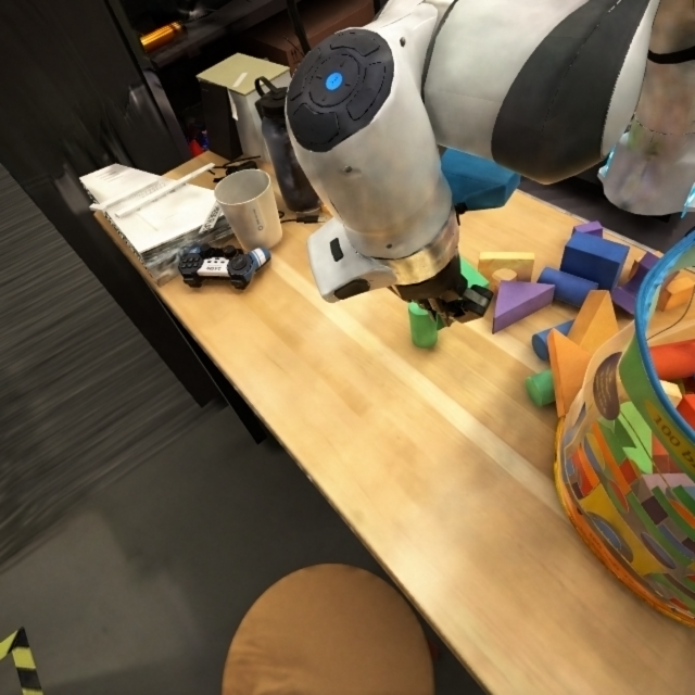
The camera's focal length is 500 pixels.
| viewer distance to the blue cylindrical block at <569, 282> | 694 mm |
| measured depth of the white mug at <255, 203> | 811 mm |
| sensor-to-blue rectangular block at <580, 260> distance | 687 mm |
